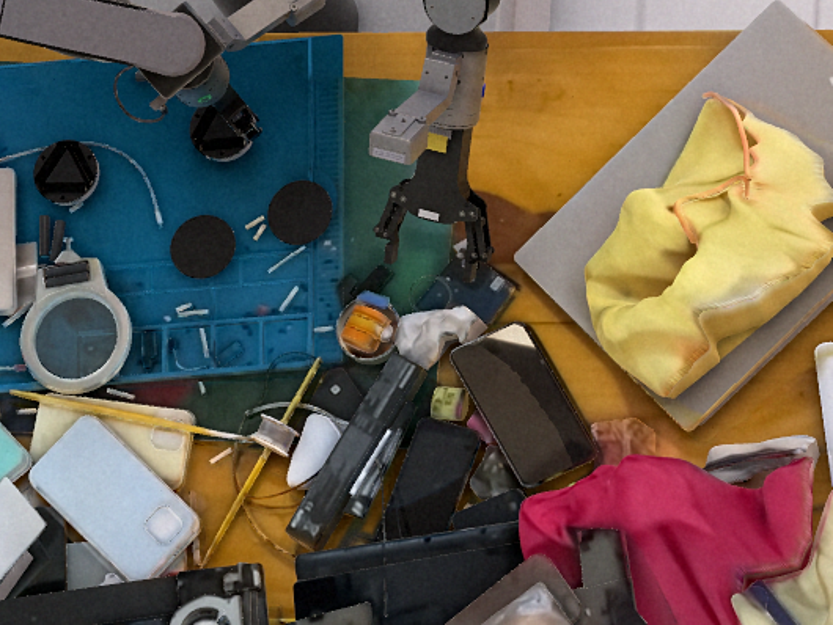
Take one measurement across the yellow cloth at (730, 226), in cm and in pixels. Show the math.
True span ≈ 27.2 cm
Edges: (625, 368), (797, 136)
Span in pixels = √((797 − 625)² + (368 − 136)²) = 289 px
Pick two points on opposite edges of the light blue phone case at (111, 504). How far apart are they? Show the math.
True span ≈ 9.2 cm
Edges: (82, 535), (149, 466)
Span in pixels = √((149 − 82)² + (535 − 466)²) = 96 px
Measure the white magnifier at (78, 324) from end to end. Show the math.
True span ≈ 14.0 cm
Edges: (61, 394), (96, 257)
Span in pixels = √((96 − 61)² + (394 − 257)²) = 141 px
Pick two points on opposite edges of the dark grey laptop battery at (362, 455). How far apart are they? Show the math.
True span ≈ 5.4 cm
Edges: (338, 441), (386, 470)
Span in pixels = √((386 − 338)² + (470 − 441)²) = 56 px
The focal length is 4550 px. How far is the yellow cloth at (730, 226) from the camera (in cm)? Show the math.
Depth = focal length × true span / span in pixels = 4550 × 27.2 / 289 = 428.2 cm
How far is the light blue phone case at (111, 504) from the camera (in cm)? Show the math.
Depth = focal length × true span / span in pixels = 4550 × 9.2 / 96 = 436.0 cm
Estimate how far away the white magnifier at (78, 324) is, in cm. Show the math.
Depth = focal length × true span / span in pixels = 4550 × 14.0 / 141 = 451.8 cm
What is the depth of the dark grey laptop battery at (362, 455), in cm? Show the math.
Depth = focal length × true span / span in pixels = 4550 × 5.4 / 56 = 438.8 cm
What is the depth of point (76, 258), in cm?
448.8
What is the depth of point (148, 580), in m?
4.312
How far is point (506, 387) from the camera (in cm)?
433.6
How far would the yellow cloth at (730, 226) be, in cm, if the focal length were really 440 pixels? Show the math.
Depth = focal length × true span / span in pixels = 440 × 27.2 / 289 = 41.4 cm
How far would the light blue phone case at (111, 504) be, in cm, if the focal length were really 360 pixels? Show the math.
Depth = focal length × true span / span in pixels = 360 × 9.2 / 96 = 34.5 cm
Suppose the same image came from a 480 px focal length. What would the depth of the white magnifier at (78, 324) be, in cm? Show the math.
Depth = focal length × true span / span in pixels = 480 × 14.0 / 141 = 47.7 cm
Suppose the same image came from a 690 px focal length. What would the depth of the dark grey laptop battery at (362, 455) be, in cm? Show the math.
Depth = focal length × true span / span in pixels = 690 × 5.4 / 56 = 66.5 cm
